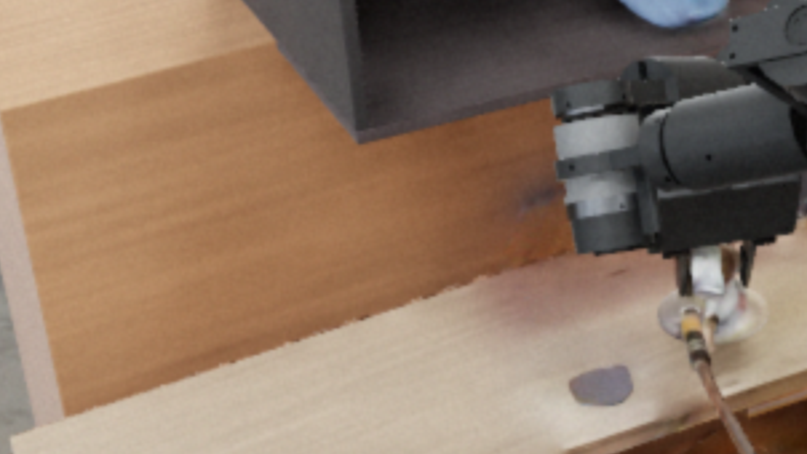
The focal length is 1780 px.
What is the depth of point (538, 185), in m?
2.211
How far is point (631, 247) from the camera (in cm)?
144.2
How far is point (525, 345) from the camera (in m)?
2.006
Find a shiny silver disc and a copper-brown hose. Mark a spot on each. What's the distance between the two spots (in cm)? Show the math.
Shiny silver disc: pixel (717, 289), depth ≈ 183.5 cm
Copper-brown hose: pixel (738, 431), depth ≈ 169.5 cm
Difference across the image ≈ 11.9 cm
Depth difference = 183.5 − 169.5 = 14.0 cm
Straight-line distance = √(difference across the image² + depth difference²) = √(11.9² + 14.0²) = 18.4 cm
